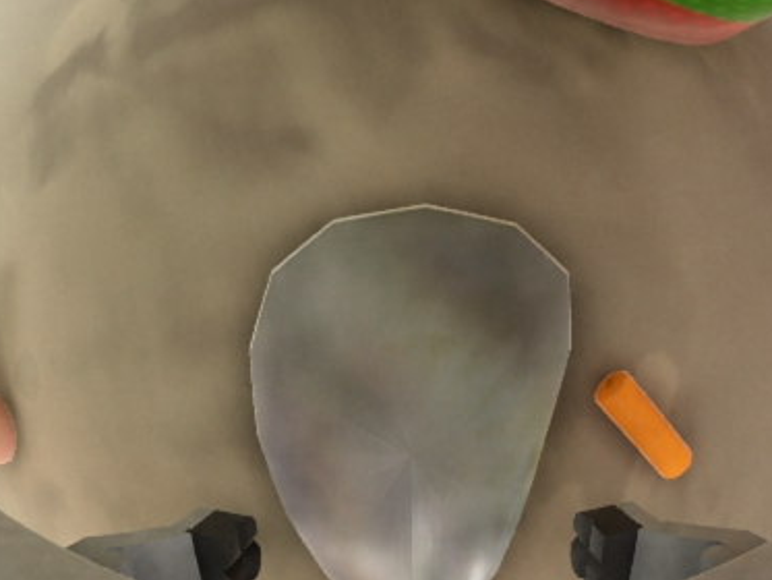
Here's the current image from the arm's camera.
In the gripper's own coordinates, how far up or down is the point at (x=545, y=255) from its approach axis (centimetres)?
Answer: up: 7.3
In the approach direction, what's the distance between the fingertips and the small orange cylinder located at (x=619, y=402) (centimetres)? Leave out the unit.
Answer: 1.5
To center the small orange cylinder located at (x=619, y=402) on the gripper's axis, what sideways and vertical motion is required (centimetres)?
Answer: right: 5.9, up: 3.2
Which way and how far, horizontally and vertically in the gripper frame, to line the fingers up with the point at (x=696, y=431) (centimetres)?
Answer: right: 10.2, up: 1.5
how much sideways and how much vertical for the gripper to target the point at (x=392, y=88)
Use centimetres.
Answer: left: 0.8, up: 13.6
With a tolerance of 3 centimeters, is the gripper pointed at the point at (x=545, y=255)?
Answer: nope
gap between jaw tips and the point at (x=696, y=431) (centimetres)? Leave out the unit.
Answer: 10.7
